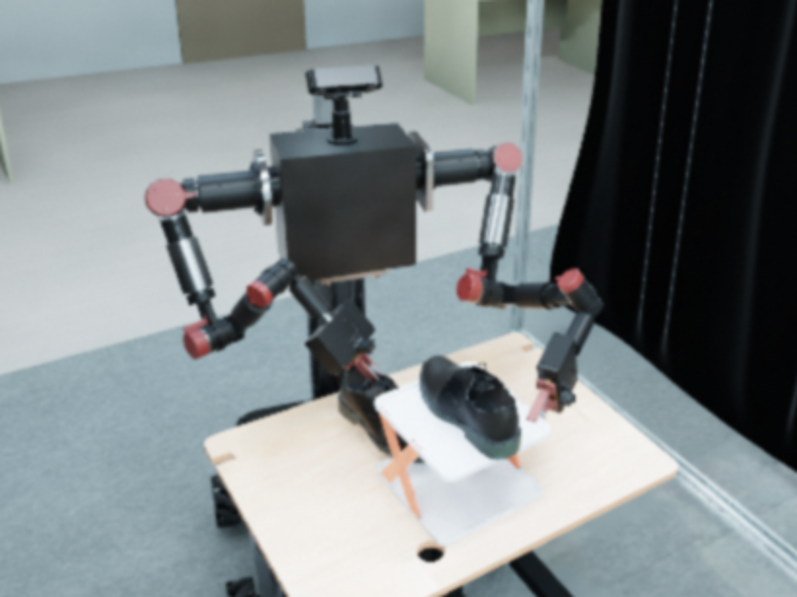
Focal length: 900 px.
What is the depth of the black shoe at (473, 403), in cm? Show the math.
Physical size ≈ 11.5 cm
Edges: (453, 424), (498, 379)
Size in the image = √((498 − 453)² + (424 − 379)²) = 64 px
Distance from the camera = focal length × physical size ÷ size in the image = 900 × 11.5 ÷ 64 = 161.7 cm
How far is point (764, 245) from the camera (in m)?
2.73
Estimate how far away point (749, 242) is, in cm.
280.9
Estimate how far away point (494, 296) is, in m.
2.02
